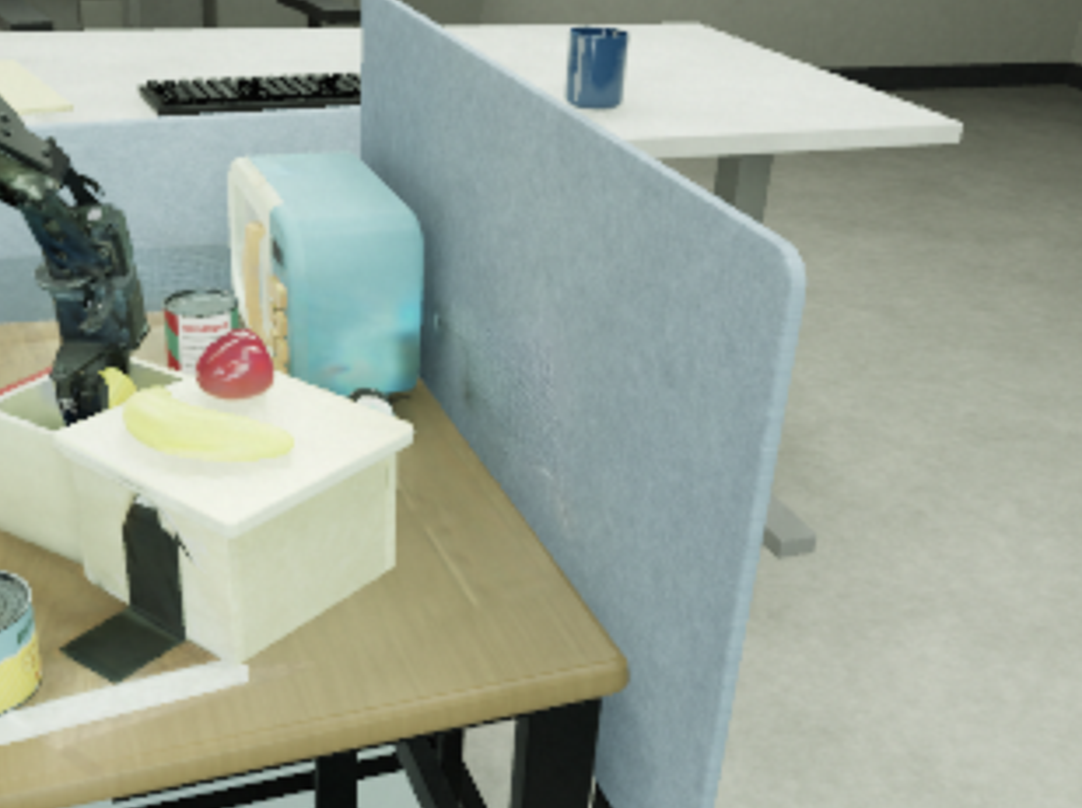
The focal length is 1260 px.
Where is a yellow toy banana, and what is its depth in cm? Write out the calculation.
Location: (183, 421)
Endpoints: (122, 406), (276, 458)
Apparent span = sqrt((276 - 122)**2 + (458 - 406)**2) = 163 px
Actual span ~ 9.0 cm
Distance = focal length * actual span / apparent span = 1260 * 9.0 / 163 = 69.6 cm
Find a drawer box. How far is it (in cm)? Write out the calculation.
Location: (169, 529)
Endpoints: (80, 532), (394, 521)
Apparent span = sqrt((394 - 80)**2 + (532 - 521)**2) = 314 px
Actual span ~ 18.5 cm
Distance = focal length * actual span / apparent span = 1260 * 18.5 / 314 = 74.2 cm
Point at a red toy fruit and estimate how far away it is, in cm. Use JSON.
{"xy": [239, 369], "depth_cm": 74.1}
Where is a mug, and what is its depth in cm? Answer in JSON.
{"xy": [604, 89], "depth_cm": 166.4}
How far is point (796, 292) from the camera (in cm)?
53.0
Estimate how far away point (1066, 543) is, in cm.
215.4
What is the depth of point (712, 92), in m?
1.82
